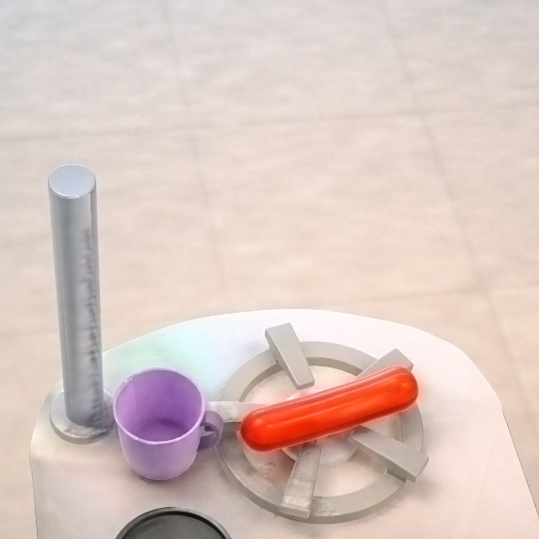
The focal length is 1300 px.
**Estimate the true distance between the purple cup at pixel (153, 433) and the red hot dog at pixel (381, 401).
a) 0.041 m
b) 0.022 m
c) 0.076 m
d) 0.140 m**
d

**i wonder if the red hot dog at pixel (381, 401) is wider than 0.016 m
a) Yes
b) No**
a

**I'm wondering whether the purple cup at pixel (153, 433) is less wide than 0.09 m.
a) Yes
b) No**
a

**what length is the red hot dog at pixel (381, 401)
a) 0.111 m
b) 0.073 m**
a

